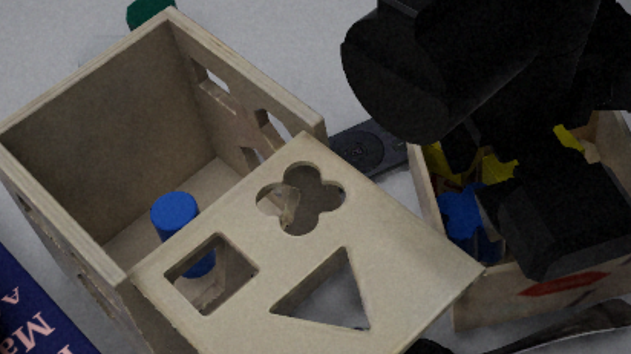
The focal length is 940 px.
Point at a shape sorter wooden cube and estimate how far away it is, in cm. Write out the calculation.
Pixel: (121, 123)
Opposite edges: (110, 324), (321, 116)
Size in pixels = sqrt((321 - 110)^2 + (324 - 116)^2) = 296 px
Real size ≈ 17.2 cm
Distance = focal length * real size / size in pixels = 940 * 17.2 / 296 = 54.6 cm
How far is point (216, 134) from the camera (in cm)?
63.7
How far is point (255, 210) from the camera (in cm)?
48.1
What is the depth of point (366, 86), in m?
0.384
